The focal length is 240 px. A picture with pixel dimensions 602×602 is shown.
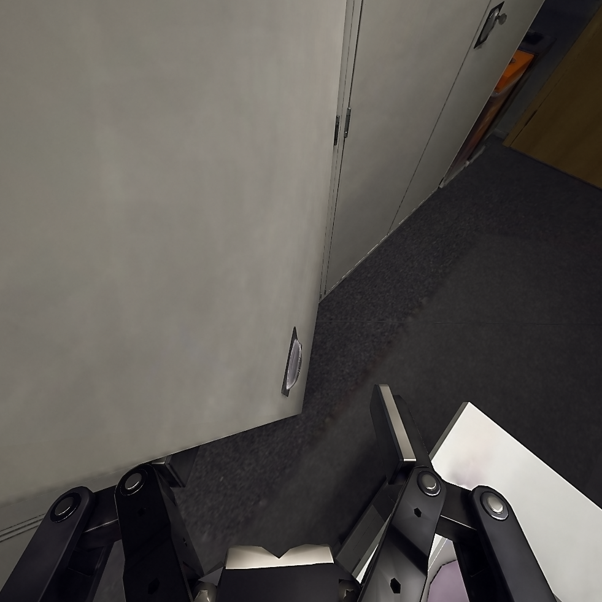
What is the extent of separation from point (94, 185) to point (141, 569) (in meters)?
0.090

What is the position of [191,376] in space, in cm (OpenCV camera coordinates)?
(-3.3, 2.3, 7.2)

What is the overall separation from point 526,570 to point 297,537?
4.428 feet

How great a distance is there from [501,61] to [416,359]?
4.767 feet

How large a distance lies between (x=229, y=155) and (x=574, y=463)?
184.3 centimetres

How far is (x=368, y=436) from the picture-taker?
1.171 meters

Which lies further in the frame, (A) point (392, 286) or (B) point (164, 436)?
(A) point (392, 286)

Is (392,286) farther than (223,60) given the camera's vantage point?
Yes

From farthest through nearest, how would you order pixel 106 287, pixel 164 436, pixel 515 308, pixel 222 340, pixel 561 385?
pixel 515 308, pixel 561 385, pixel 222 340, pixel 164 436, pixel 106 287

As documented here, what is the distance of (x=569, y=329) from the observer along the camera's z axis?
1.357 metres

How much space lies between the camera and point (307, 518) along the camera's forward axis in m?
1.048

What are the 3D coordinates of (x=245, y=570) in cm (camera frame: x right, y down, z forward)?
(-1.5, 7.5, 6.7)

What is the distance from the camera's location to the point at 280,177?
0.465ft

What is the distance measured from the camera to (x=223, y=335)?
0.092 m

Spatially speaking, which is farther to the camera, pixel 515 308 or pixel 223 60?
pixel 515 308

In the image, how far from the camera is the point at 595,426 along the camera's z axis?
45.34 inches

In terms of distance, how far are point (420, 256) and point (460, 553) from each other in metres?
1.740

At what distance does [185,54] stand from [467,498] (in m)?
0.147

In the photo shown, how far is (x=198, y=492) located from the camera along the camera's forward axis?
1103 mm

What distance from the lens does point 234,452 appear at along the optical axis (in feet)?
3.818

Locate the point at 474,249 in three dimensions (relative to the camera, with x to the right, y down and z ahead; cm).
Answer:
(117.8, -35.0, 160.9)

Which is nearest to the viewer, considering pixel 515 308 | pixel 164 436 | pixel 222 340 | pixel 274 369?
pixel 164 436

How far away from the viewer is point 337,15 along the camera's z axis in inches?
11.74
